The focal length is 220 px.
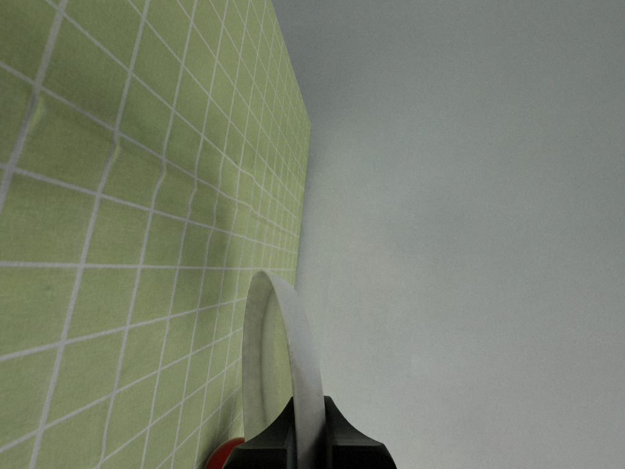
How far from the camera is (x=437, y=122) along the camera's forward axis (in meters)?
0.620

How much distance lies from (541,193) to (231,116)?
723 mm

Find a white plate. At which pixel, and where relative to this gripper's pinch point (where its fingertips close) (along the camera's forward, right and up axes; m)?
[281,367], offset (0.045, -0.026, 0.004)

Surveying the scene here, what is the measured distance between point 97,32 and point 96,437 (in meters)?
0.274

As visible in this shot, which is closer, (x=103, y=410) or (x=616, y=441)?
(x=103, y=410)

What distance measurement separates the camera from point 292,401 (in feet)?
0.437

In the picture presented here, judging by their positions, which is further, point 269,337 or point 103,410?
point 269,337

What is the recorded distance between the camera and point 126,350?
172mm

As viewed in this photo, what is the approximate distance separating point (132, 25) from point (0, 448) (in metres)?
0.269

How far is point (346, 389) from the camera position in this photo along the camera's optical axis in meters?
0.561

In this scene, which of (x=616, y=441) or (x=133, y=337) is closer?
(x=133, y=337)

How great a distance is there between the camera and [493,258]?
542 millimetres

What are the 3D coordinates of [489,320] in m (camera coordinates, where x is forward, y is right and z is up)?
(0.524, 0.423, -0.205)

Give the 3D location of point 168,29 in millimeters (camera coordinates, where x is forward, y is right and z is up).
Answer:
(189, -124, 177)

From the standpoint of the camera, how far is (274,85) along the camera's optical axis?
1.348 ft

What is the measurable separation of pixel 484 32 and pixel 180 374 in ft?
3.442

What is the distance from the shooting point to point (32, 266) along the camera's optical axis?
0.391 ft

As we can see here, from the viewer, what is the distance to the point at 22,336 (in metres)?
0.118
